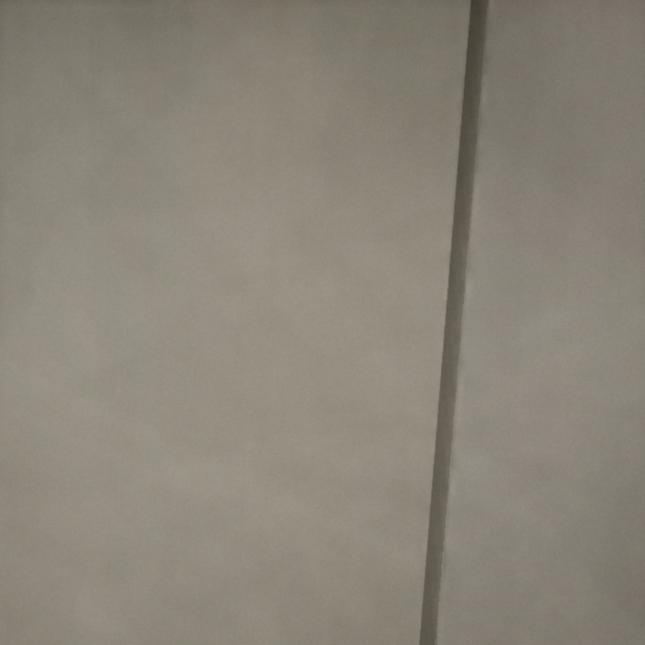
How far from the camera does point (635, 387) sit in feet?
1.795

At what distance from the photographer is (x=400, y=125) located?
18.92 inches

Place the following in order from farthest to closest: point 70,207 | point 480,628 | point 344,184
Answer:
point 480,628 → point 344,184 → point 70,207

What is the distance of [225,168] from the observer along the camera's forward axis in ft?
1.515

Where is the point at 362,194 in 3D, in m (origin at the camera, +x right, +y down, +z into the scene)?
(0.010, -0.031, 0.482)

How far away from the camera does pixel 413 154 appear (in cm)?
48.5

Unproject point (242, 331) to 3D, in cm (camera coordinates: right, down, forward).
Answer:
(-1.9, 0.2, 48.0)

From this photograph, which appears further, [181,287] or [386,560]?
[386,560]

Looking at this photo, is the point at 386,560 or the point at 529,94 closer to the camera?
the point at 529,94

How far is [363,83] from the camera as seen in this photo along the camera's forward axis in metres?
0.471

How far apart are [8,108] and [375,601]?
6.90 inches

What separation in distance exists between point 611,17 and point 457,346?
9.1 cm

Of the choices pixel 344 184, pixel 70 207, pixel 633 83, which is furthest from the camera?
pixel 633 83

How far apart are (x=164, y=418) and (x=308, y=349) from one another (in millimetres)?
40

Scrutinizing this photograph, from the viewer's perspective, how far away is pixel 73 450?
46.9cm

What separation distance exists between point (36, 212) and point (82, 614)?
0.344 feet

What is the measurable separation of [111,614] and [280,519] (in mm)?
49

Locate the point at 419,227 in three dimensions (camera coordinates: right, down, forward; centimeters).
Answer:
(2.4, -2.3, 49.4)

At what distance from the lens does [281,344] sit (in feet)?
1.597

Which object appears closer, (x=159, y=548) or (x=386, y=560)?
(x=159, y=548)

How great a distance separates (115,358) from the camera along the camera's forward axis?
46.6cm

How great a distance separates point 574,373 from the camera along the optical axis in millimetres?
535
